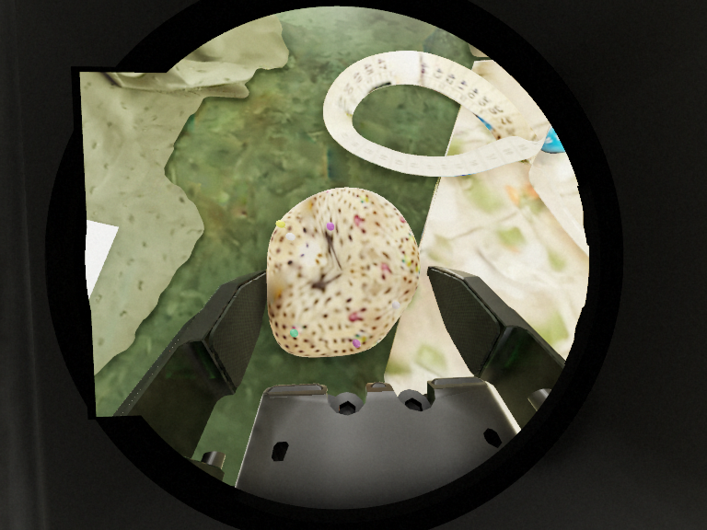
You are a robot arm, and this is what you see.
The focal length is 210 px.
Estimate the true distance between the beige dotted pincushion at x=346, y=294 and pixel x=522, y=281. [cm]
11.1

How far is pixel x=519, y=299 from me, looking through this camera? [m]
0.125

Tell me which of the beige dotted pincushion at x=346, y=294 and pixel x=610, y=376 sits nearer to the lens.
pixel x=610, y=376

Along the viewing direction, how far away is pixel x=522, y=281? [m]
0.127

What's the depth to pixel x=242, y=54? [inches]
5.7

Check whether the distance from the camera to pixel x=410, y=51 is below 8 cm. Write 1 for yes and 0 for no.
0

